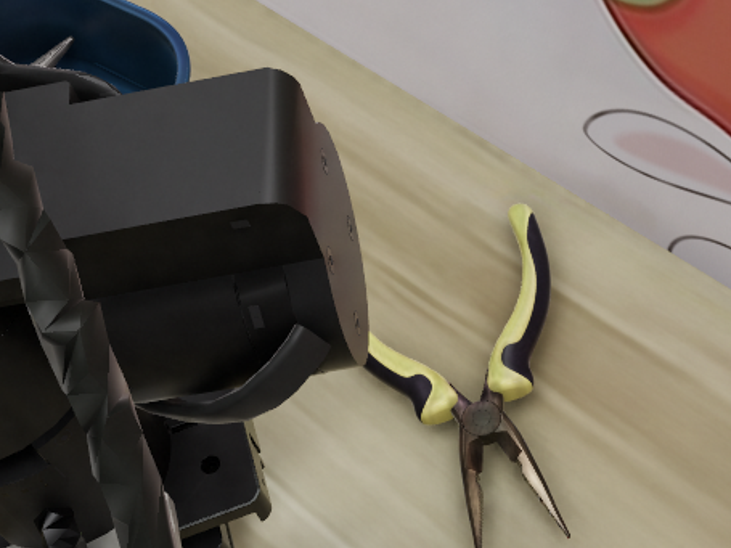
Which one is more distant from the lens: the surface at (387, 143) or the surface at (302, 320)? the surface at (387, 143)
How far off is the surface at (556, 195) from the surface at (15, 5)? roughly 288mm
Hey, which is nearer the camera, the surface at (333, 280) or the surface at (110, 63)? the surface at (333, 280)
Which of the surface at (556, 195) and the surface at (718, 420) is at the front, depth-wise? the surface at (718, 420)
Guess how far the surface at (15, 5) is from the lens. roughly 601mm
